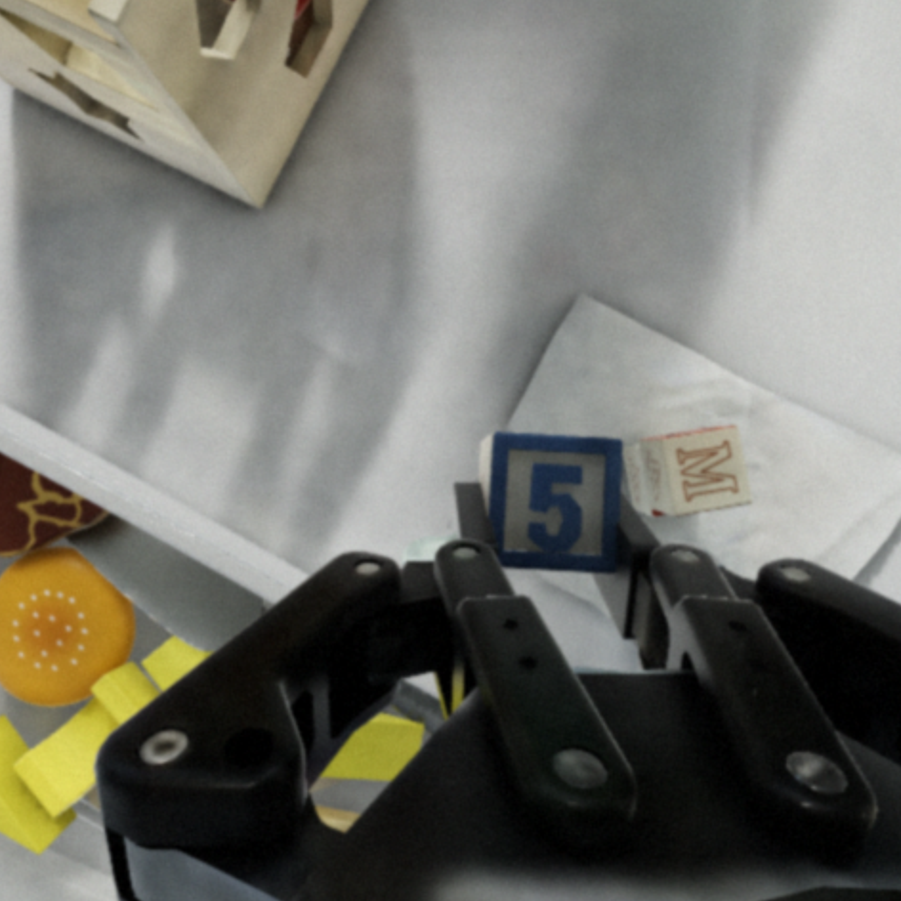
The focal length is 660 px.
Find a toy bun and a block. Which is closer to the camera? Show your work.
Toy bun: at (46, 606), depth ≈ 29.8 cm
Block: at (571, 481), depth ≈ 14.6 cm
Comparison: 14.6 < 29.8
Closer: block
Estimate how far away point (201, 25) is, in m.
0.271
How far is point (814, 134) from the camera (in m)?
0.316
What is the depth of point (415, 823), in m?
0.071
